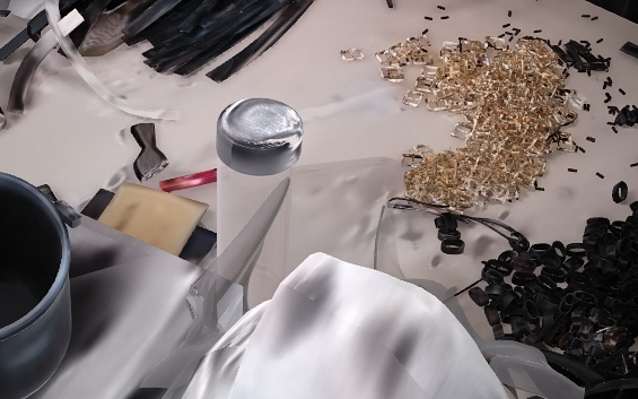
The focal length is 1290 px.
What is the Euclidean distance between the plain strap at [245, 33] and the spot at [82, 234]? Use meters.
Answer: 0.49
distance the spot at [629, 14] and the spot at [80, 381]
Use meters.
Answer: 1.20
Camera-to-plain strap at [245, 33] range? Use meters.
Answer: 1.48
